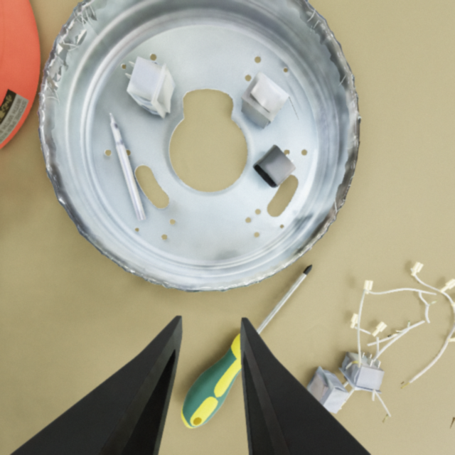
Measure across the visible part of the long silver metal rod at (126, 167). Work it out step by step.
True span: about 9.4 cm
Edges: (110, 113), (142, 219)
Span in the image = sqrt((142 - 110)^2 + (219 - 113)^2) = 111 px
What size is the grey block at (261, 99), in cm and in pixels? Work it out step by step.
True span: about 3.0 cm
Edges: (246, 89), (278, 111)
Span in the image = sqrt((278 - 246)^2 + (111 - 89)^2) = 39 px
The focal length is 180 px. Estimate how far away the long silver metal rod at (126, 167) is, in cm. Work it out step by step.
Depth = focal length * true span / span in the image = 180 * 9.4 / 111 = 15.2 cm
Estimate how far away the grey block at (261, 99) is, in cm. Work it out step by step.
Depth = focal length * true span / span in the image = 180 * 3.0 / 39 = 13.8 cm
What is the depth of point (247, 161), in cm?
17.3
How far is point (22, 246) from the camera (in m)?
0.174
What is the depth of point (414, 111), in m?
0.177
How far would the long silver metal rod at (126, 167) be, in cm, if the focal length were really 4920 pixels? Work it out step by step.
Depth = focal length * true span / span in the image = 4920 * 9.4 / 111 = 416.6 cm
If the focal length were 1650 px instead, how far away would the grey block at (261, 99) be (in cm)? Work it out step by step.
Depth = focal length * true span / span in the image = 1650 * 3.0 / 39 = 126.9 cm
